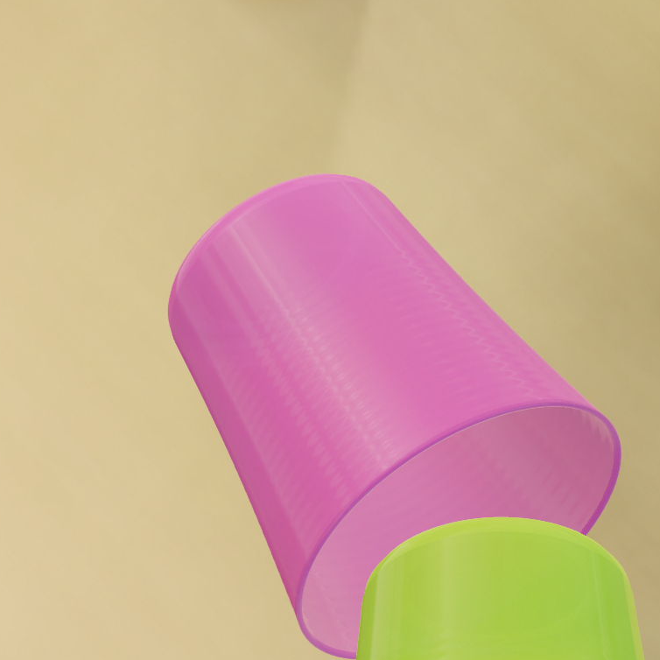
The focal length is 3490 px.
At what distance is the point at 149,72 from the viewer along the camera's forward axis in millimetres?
792

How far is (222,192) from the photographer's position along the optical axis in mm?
777

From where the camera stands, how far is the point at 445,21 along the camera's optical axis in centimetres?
80.1

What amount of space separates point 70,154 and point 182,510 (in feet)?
0.305

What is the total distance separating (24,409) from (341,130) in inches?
3.91

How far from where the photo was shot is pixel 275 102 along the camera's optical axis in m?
0.789

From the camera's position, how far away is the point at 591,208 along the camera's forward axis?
777mm

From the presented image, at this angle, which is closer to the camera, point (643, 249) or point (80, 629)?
point (80, 629)

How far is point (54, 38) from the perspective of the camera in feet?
2.612

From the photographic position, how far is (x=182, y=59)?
2.605 feet

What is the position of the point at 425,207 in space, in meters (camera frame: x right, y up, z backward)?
(0.021, 0.027, -0.776)

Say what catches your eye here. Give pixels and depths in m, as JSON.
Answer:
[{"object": "purple plastic cup", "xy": [445, 418], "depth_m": 0.667}]

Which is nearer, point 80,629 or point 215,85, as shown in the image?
point 80,629

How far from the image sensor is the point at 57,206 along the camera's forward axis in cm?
77.4

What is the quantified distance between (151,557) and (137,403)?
3.7 centimetres

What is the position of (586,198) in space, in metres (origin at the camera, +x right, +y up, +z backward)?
(0.057, 0.029, -0.778)

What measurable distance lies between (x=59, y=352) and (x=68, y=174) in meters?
0.045
